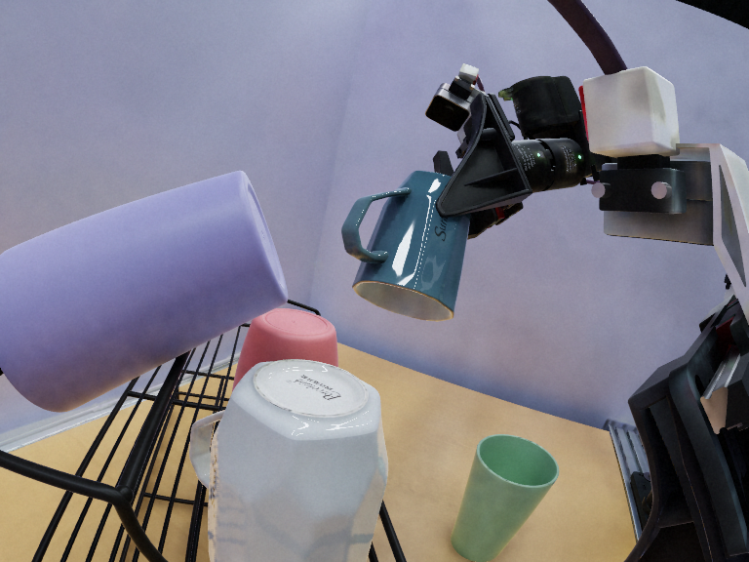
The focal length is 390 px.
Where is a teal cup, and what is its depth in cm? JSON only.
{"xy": [409, 228], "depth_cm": 28.6}
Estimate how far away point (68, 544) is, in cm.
12.3
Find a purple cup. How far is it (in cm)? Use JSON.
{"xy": [77, 331], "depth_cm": 11.6}
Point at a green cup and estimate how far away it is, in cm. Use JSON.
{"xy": [506, 497], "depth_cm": 29.5}
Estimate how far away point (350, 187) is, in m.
0.864
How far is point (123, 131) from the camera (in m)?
0.392
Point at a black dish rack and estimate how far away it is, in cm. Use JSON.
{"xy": [150, 431], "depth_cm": 10.8}
